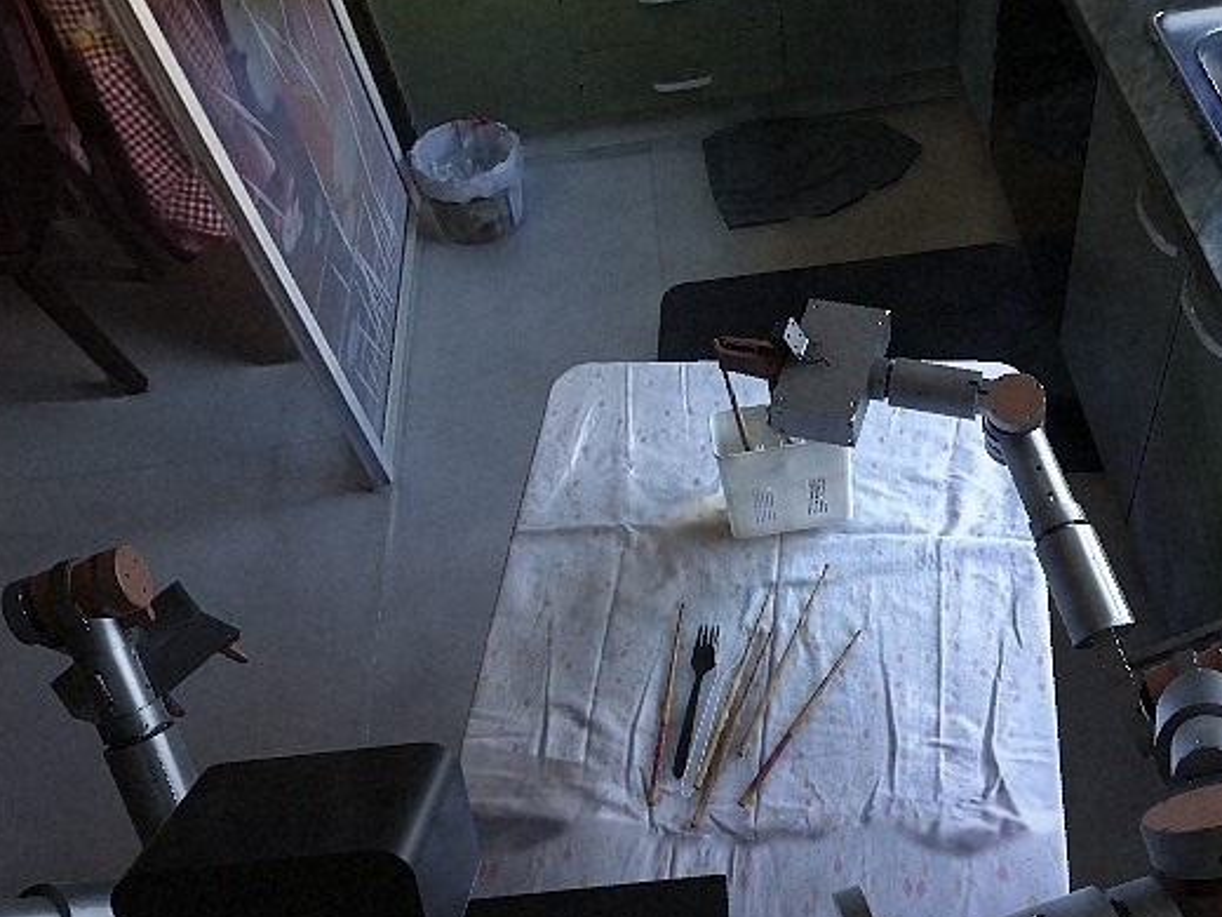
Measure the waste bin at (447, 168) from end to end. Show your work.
Physical size ≈ 31.0 cm
Edges: (465, 120), (465, 246)
Size in pixels = 246 - 120 = 126 px
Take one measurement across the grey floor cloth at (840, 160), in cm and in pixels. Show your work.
Physical size ≈ 52.9 cm
Edges: (709, 180), (923, 149)
Size in pixels = √((923 - 709)² + (180 - 149)²) = 216 px
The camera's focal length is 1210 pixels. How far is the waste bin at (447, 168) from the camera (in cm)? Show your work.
Depth = focal length · physical size / size in pixels = 1210 · 31.0 / 126 = 297.7 cm
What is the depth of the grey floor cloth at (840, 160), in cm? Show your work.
Depth = focal length · physical size / size in pixels = 1210 · 52.9 / 216 = 296.3 cm
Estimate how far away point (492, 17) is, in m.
2.71
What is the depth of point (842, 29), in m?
2.84
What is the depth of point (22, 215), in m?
2.39
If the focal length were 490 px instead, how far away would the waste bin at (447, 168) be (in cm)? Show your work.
Depth = focal length · physical size / size in pixels = 490 · 31.0 / 126 = 120.6 cm
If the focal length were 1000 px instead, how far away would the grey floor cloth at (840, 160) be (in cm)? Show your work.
Depth = focal length · physical size / size in pixels = 1000 · 52.9 / 216 = 244.9 cm
